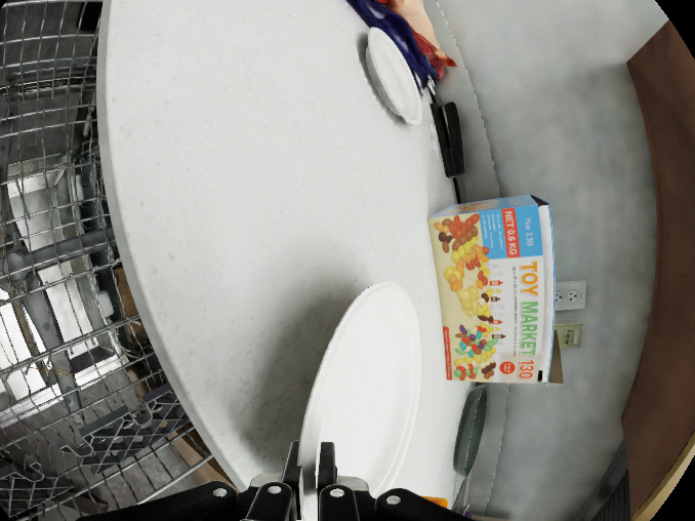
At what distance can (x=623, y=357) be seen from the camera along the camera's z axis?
46.3 centimetres

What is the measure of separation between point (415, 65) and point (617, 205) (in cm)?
51.9

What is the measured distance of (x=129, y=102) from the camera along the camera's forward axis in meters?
0.090

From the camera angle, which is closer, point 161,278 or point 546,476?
point 161,278

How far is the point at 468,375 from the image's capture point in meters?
0.423

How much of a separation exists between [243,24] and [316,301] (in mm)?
208

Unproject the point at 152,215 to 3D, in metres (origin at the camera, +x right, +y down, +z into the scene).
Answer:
(-0.085, -0.020, 0.103)

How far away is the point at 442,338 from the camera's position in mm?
429

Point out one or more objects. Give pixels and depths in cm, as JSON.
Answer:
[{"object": "white plate", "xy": [383, 68], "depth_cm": 33.9}, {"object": "black stapler", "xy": [456, 149], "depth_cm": 51.5}, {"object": "dark grey round plate", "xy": [462, 451], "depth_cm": 50.2}, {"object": "colourful play food set box", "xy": [494, 252], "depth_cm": 35.5}]

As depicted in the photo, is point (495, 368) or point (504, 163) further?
point (504, 163)

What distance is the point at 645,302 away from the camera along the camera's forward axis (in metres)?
0.411

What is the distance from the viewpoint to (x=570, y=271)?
51.7 centimetres

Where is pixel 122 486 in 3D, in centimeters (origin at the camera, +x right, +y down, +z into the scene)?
(-77.3, 80.8, 54.4)

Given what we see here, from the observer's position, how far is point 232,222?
0.140m

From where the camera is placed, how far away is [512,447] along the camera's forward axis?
705mm

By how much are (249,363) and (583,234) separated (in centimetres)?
67.8

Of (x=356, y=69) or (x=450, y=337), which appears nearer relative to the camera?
(x=356, y=69)

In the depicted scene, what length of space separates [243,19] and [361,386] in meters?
0.269
